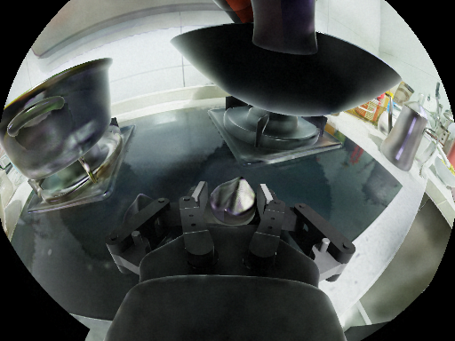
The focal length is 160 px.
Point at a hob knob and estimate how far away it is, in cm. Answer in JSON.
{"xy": [238, 202], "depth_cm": 14.4}
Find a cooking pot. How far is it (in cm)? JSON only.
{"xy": [80, 99], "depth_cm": 12.2}
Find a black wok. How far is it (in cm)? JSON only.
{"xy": [275, 78], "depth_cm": 13.2}
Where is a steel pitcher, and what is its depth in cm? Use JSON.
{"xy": [401, 156], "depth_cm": 21.3}
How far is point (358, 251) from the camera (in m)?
0.12
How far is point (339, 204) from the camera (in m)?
0.16
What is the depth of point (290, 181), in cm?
19.6
